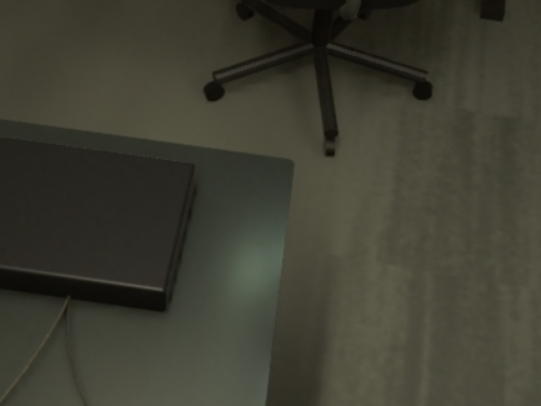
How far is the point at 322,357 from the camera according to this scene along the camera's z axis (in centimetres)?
256.0

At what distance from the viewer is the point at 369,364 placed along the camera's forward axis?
255.9cm

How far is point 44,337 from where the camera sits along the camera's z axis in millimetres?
1659

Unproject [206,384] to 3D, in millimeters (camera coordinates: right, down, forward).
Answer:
(-93, 265, 1626)

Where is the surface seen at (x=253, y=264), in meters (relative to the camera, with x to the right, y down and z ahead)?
(-0.028, 0.098, 1.777)

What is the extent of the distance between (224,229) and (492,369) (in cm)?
101.9

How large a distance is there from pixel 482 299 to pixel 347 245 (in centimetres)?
35.5

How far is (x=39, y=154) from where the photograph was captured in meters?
1.823

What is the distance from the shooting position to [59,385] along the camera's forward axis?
1.607 metres

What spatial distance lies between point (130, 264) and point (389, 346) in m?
1.059

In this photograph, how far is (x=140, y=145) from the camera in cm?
193.1

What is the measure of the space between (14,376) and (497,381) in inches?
51.57

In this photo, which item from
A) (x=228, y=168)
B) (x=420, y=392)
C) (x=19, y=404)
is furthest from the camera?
(x=420, y=392)

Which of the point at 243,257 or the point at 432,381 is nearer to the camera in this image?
the point at 243,257

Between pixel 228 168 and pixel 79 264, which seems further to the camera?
pixel 228 168

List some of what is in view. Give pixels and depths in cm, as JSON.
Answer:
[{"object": "dark grey flat box", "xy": [90, 237], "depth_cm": 171.5}]

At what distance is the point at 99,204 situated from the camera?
1.761m

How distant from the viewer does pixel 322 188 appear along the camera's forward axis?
9.530ft
